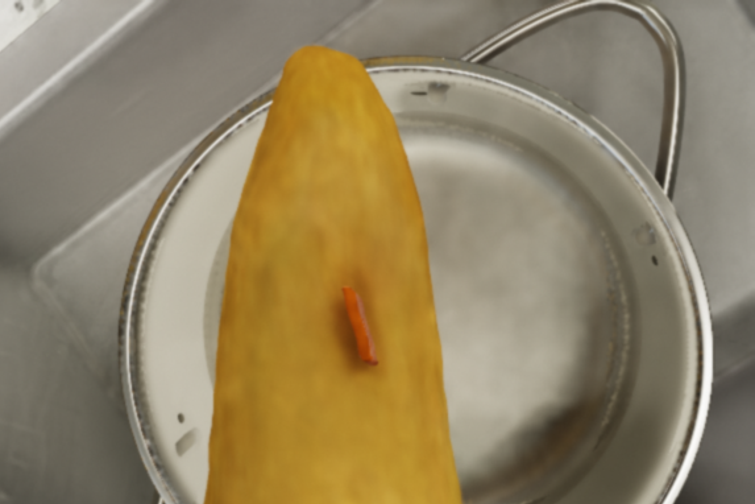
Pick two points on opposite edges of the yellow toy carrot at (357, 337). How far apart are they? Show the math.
Actual size: about 2.8 cm
Endpoints: (216, 337), (442, 337)
Size in the image = 442 - 216 = 226 px
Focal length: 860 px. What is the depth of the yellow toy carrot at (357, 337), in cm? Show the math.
Depth = focal length * actual size / size in the image = 860 * 2.8 / 226 = 10.7 cm
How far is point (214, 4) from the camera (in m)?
0.194
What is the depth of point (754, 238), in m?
0.229
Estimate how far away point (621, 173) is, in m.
0.180
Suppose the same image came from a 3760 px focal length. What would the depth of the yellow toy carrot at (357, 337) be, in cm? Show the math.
Depth = focal length * actual size / size in the image = 3760 * 2.8 / 226 = 46.6 cm
